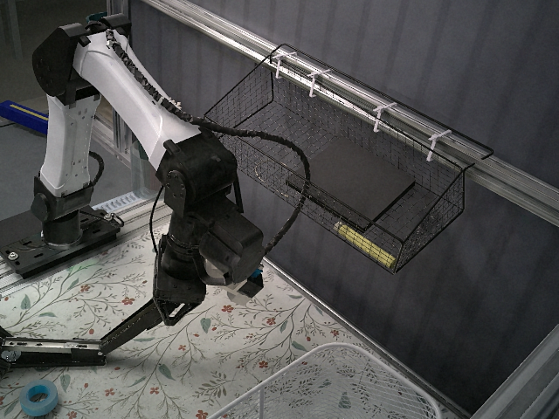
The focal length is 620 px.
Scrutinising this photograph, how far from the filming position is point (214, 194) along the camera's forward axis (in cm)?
76.7

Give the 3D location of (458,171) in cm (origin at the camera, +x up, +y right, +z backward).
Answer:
(4.8, 22.8, -78.5)

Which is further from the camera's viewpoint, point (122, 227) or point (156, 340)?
point (122, 227)

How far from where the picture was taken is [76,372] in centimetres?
90.1

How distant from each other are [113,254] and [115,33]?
1.509 ft

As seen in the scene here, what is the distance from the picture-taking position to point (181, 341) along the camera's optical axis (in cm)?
96.8

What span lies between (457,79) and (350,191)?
0.659ft

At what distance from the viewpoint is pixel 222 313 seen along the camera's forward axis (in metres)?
1.025

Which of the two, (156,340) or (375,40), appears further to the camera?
(156,340)

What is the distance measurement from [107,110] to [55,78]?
74.5 centimetres

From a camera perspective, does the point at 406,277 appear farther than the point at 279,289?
No

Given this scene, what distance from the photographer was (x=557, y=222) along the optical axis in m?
0.715

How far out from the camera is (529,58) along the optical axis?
70.1 cm

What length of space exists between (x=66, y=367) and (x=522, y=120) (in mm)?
709

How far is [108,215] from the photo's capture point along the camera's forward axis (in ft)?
3.751

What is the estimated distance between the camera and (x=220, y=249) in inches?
28.95

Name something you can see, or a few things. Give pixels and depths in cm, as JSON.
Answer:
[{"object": "black wire basket", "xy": [462, 171], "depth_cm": 76.9}, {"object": "white mesh basket", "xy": [270, 380], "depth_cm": 37.5}, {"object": "blue tape roll", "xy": [48, 402], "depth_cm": 83.5}, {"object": "blue box", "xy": [29, 113], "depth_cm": 140.4}]

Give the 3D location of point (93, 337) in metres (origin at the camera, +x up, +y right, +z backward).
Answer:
(-0.197, -0.288, -0.955)
